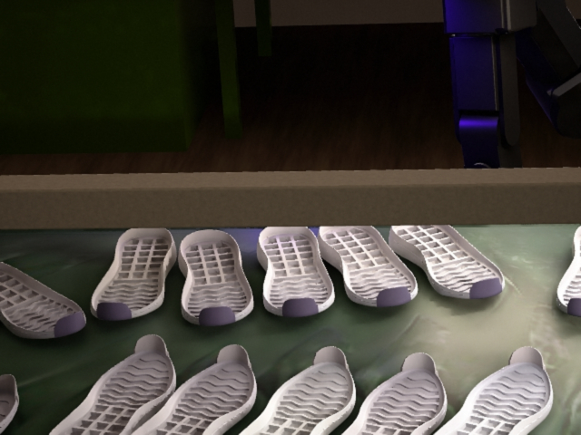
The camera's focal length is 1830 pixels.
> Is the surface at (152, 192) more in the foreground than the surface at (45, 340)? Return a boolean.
true
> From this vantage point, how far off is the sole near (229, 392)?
183 centimeters
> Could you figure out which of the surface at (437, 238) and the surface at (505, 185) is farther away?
the surface at (437, 238)
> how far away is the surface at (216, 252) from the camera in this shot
214 centimeters
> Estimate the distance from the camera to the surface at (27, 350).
197 centimeters
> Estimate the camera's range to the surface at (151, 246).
217 centimeters
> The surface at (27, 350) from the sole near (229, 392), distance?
26 centimeters
